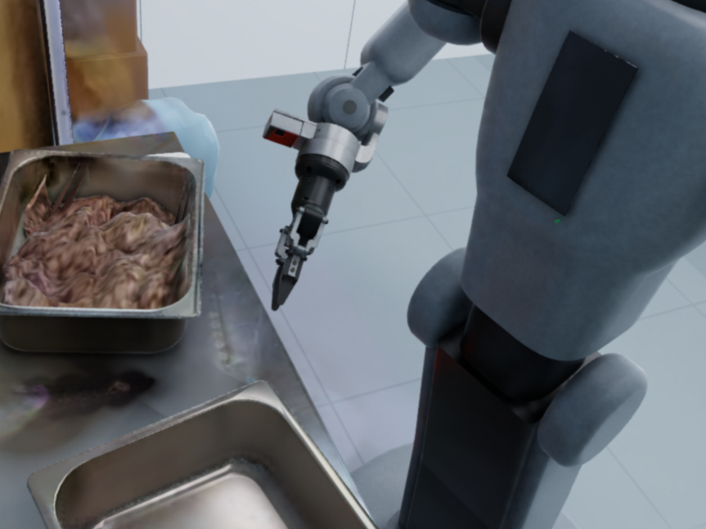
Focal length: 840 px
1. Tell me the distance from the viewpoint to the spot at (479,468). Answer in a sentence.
Relative to the camera, the spot at (479,468) sits at a depth of 108.9 centimetres.
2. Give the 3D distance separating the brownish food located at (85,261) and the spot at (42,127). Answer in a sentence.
Going straight from the brownish food located at (85,261) to the spot at (42,127) covers 101.2 centimetres.
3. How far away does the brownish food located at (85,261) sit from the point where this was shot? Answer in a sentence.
From where the picture was taken, the brownish food located at (85,261) is about 108.8 centimetres away.
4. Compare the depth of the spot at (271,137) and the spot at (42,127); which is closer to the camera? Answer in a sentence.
Of the spot at (271,137) and the spot at (42,127), nearest the camera position is the spot at (271,137).
